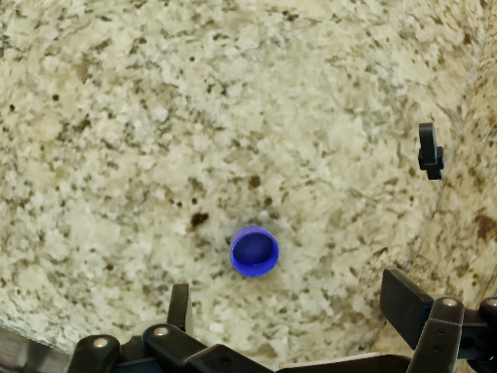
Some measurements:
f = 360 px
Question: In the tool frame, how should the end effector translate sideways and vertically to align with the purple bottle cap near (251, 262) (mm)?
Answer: left 9, down 14

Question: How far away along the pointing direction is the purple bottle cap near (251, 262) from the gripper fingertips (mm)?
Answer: 62

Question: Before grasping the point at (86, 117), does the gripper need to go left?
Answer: Yes

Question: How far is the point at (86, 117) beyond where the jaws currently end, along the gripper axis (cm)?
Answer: 6.5

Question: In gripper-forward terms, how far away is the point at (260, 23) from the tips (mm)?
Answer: 68

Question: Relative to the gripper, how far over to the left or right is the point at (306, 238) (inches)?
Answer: right 1.1

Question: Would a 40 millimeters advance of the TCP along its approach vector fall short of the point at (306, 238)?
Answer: Yes

